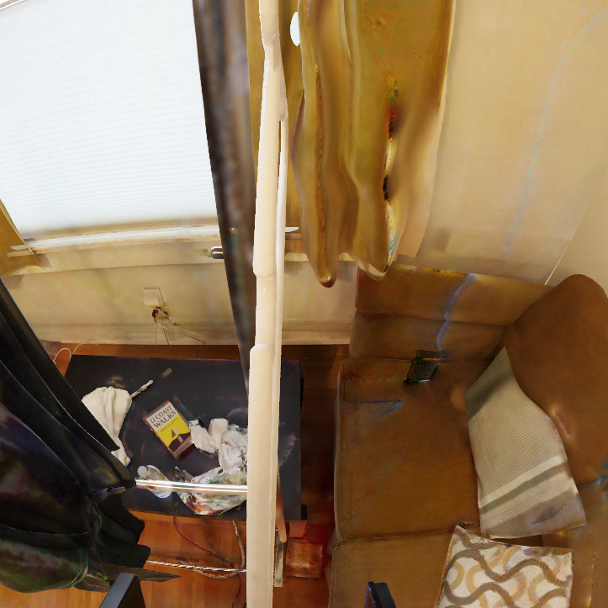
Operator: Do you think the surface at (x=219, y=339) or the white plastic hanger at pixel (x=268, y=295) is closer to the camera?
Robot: the white plastic hanger at pixel (x=268, y=295)
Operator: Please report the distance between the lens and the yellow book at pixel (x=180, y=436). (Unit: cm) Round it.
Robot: 111 centimeters
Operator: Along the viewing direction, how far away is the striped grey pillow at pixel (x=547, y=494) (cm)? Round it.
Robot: 79 centimeters
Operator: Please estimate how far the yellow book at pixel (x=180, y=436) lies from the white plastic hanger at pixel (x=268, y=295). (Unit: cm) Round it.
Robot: 113 centimeters
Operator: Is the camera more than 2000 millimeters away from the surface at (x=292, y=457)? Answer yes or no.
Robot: no
